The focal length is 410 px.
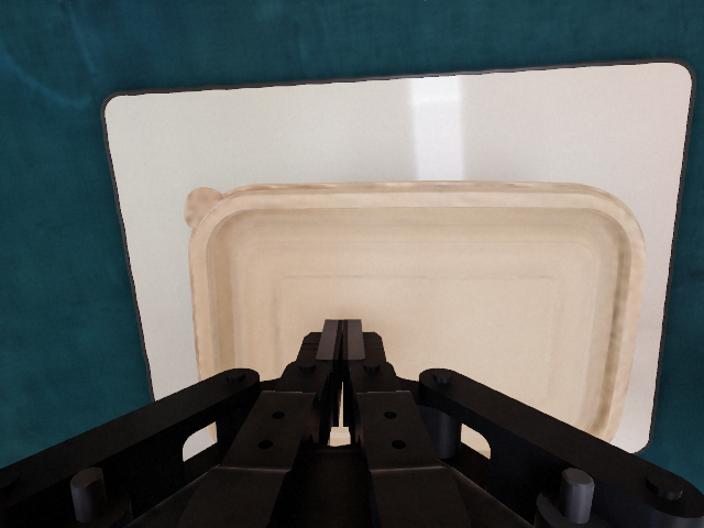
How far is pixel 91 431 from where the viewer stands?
0.276ft

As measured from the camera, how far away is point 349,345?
5.04 inches

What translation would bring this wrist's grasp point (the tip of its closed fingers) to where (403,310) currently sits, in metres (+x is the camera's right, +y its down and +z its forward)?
(0.023, -0.014, 0.008)

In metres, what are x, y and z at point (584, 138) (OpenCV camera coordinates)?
(0.118, -0.064, 0.207)

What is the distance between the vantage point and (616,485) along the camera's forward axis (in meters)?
0.069

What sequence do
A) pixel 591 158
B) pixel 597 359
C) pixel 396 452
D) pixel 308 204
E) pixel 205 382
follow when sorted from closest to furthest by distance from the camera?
pixel 396 452 < pixel 205 382 < pixel 308 204 < pixel 597 359 < pixel 591 158

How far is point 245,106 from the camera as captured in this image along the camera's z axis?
0.204m

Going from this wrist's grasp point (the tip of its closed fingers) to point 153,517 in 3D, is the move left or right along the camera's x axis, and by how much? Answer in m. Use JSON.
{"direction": "left", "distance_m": 0.028}

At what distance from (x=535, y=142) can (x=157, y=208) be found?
199mm

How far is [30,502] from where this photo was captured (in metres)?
0.067

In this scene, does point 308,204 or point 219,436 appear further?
point 308,204

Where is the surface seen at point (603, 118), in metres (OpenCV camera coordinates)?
(0.126, -0.073, 0.205)

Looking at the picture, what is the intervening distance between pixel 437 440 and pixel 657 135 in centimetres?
20.1

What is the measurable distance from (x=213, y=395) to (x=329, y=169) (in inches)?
5.53

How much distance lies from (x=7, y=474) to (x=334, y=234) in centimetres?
11.1

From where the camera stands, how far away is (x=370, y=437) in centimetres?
7.4

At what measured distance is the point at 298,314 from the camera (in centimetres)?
15.8

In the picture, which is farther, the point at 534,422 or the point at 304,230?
the point at 304,230

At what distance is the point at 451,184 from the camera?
152 millimetres

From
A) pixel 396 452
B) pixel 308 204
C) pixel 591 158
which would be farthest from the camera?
pixel 591 158

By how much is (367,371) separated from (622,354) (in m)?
0.116

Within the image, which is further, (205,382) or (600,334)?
(600,334)

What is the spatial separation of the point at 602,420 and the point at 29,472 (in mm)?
193

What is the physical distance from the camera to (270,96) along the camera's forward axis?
20.3 cm

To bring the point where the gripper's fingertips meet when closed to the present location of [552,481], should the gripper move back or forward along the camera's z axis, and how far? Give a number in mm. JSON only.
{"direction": "back", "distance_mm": 72}

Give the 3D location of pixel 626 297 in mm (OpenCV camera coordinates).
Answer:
(106, 13, 157)

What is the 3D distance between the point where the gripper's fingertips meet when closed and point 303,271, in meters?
0.034
